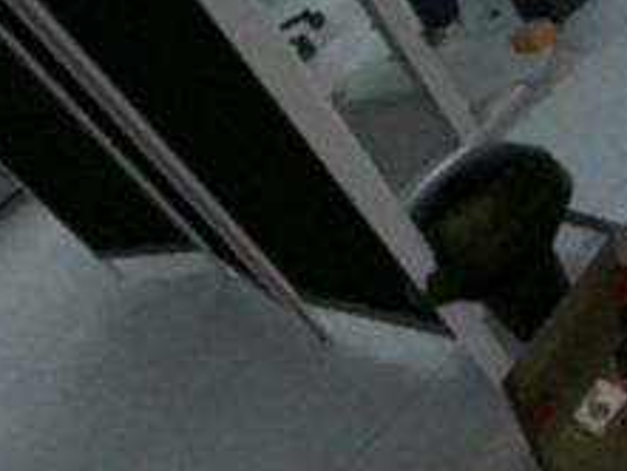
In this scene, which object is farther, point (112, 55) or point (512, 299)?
point (112, 55)

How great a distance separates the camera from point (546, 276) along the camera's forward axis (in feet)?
3.249

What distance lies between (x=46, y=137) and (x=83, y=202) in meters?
0.235

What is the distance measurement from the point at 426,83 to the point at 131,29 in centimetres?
70.5

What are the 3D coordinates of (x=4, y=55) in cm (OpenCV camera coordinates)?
(-62.7, -36.4, 180.0)

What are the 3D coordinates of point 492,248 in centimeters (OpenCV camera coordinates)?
(20.5, 1.4, 90.2)

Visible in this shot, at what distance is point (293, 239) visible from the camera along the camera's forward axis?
1.156 m

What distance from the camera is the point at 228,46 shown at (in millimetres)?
834

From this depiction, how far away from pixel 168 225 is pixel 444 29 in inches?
36.35

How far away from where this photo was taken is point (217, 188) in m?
1.235

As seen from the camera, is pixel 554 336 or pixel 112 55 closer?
pixel 554 336

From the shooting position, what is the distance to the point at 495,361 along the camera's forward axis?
0.981 metres

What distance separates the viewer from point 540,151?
37.98 inches

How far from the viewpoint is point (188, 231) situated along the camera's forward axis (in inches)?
73.66

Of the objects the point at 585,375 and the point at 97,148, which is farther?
the point at 97,148

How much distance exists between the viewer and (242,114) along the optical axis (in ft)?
3.085

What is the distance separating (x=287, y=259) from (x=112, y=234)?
1.097m
